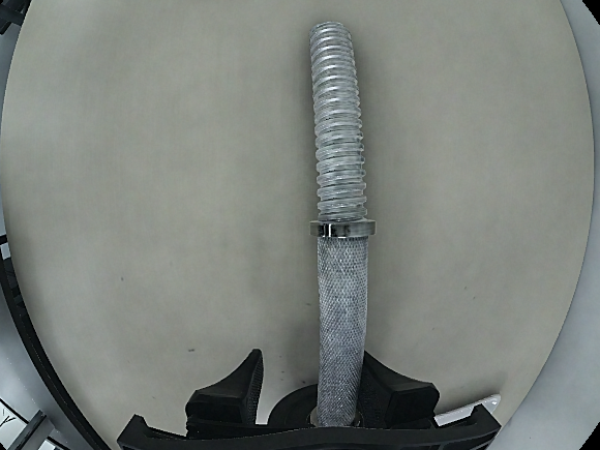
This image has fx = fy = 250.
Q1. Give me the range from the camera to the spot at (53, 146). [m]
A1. About 0.126 metres

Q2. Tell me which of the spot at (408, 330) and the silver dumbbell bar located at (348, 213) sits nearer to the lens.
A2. The silver dumbbell bar located at (348, 213)

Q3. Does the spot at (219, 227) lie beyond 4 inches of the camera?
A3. Yep

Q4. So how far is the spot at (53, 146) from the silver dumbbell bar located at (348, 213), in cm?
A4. About 22.9 centimetres

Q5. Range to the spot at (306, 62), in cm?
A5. About 13.1 centimetres

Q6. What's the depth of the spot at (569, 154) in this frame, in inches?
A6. About 6.0 inches

